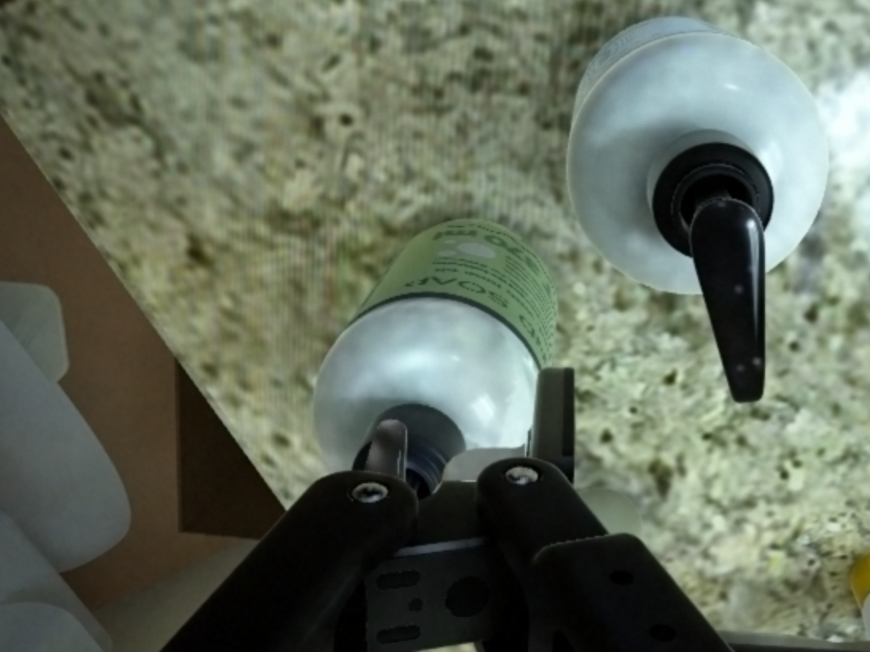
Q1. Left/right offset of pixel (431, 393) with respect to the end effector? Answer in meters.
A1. left 0.067m

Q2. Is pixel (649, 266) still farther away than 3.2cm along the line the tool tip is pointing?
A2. yes

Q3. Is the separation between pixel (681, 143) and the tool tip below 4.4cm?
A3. no

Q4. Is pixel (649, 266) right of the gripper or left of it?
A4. left

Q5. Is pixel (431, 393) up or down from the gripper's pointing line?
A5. down

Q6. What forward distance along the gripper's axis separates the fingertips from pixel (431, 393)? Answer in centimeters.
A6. approx. 7.1cm

